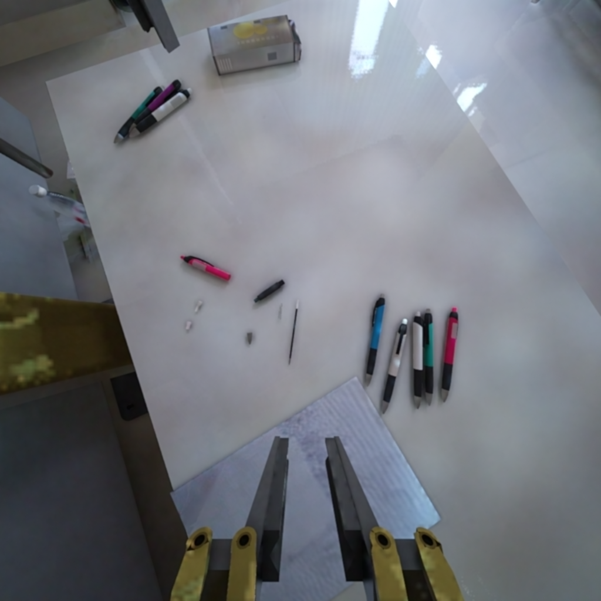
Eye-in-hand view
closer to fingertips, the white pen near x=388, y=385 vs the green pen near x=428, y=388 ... The white pen.
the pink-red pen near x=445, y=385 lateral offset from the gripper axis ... Right: 20.0 centimetres.
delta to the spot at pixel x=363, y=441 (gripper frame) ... Right: 8.2 centimetres; down: 5.9 centimetres; forward: 11.2 centimetres.
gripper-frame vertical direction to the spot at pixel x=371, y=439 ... Down.
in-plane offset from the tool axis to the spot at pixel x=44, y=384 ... Left: 41.2 centimetres; up: 0.8 centimetres.
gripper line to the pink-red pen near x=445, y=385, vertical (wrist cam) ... Up: 1.7 centimetres.
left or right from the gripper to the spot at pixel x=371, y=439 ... Right.
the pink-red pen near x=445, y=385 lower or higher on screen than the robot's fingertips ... Higher.
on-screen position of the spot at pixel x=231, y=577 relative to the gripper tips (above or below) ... Below.
